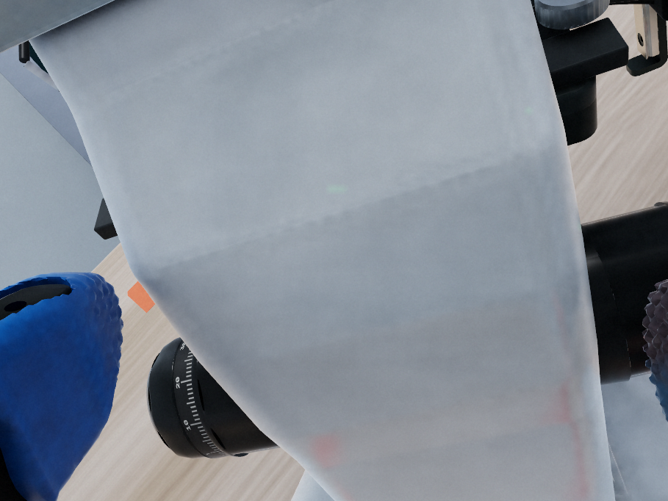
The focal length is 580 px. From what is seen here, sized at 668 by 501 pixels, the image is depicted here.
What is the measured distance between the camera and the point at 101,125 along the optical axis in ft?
0.294

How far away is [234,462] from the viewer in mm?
321

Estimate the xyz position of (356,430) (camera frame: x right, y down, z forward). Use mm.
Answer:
(5, 38, 120)

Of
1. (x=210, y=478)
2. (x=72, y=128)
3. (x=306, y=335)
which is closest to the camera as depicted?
(x=306, y=335)

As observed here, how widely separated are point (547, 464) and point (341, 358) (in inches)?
2.57

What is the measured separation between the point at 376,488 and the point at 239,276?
7.9 cm

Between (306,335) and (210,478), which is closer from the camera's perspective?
(306,335)

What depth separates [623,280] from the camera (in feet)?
0.462

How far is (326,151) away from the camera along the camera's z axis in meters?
0.083

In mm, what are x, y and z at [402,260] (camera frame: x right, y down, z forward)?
(10, 2, 89)

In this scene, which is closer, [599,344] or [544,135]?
[544,135]

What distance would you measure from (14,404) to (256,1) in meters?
0.062

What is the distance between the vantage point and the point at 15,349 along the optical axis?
70 mm

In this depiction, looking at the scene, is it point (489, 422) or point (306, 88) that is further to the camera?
point (489, 422)

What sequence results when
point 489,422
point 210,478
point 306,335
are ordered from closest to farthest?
point 306,335
point 489,422
point 210,478

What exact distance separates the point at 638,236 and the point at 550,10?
0.199ft

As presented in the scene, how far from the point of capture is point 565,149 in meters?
0.083

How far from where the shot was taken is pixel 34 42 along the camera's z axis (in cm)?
8.7

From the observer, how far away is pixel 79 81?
0.288 feet

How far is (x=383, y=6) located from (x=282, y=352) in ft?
0.191

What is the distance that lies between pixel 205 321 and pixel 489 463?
0.078 metres

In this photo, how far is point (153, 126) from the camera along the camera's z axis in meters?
0.088

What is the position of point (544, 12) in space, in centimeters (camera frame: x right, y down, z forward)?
(5.3, -6.0, 14.8)
